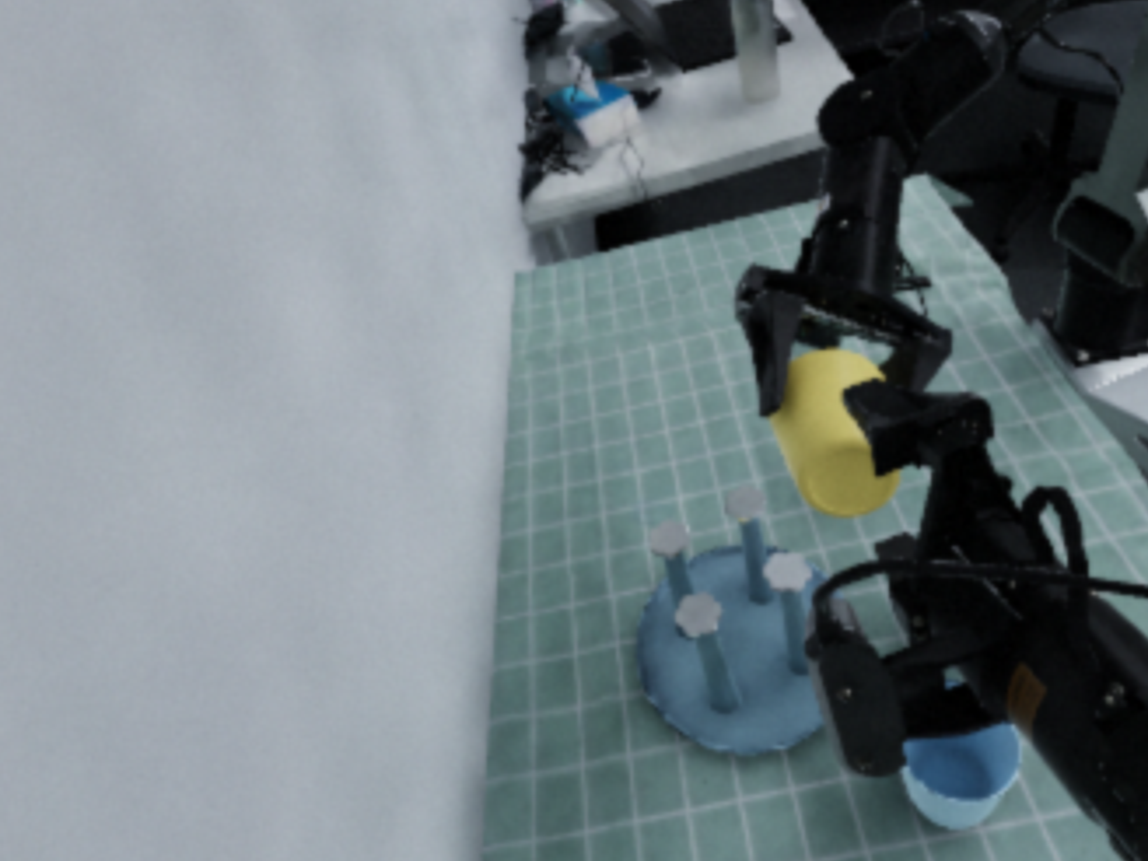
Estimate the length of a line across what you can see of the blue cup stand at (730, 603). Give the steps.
Physical size ≈ 20.0 cm
Edges: (727, 752), (734, 490)
Apparent size = √((734 - 727)² + (752 - 490)²) = 262 px
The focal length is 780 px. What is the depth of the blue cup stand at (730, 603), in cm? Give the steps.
Depth = focal length · physical size / apparent size = 780 · 20.0 / 262 = 59.5 cm
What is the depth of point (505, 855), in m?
0.57
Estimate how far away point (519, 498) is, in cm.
82.8
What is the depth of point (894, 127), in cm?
53.9
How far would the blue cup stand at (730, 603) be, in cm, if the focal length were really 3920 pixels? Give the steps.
Depth = focal length · physical size / apparent size = 3920 · 20.0 / 262 = 299.2 cm
